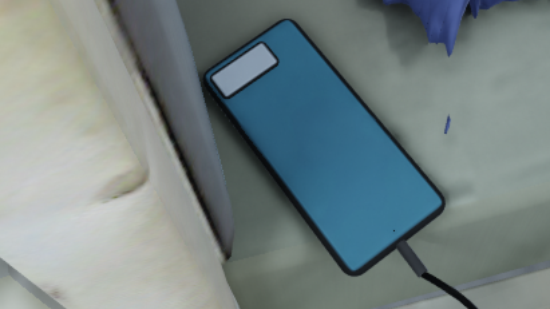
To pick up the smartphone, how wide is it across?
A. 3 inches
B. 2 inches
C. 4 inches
A
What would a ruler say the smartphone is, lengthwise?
6 inches
